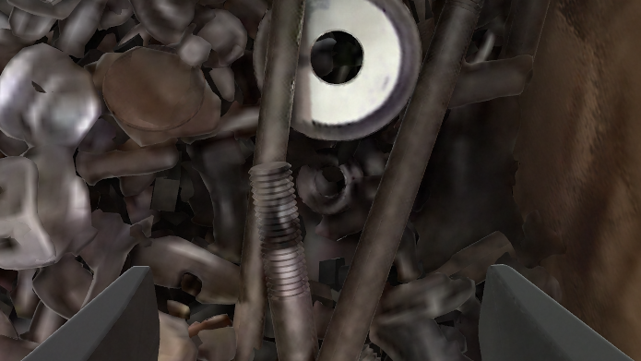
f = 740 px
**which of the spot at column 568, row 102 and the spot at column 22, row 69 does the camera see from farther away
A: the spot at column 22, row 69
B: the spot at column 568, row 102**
B

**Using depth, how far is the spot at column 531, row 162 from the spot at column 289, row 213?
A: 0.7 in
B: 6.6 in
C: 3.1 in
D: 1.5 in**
C

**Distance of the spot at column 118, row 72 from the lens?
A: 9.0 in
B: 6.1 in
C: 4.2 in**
B

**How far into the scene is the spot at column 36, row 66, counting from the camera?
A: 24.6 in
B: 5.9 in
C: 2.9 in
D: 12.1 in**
B

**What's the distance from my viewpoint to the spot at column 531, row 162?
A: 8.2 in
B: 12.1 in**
A

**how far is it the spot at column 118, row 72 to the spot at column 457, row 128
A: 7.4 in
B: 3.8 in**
B

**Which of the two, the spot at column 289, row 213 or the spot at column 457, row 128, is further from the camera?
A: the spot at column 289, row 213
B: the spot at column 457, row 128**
B

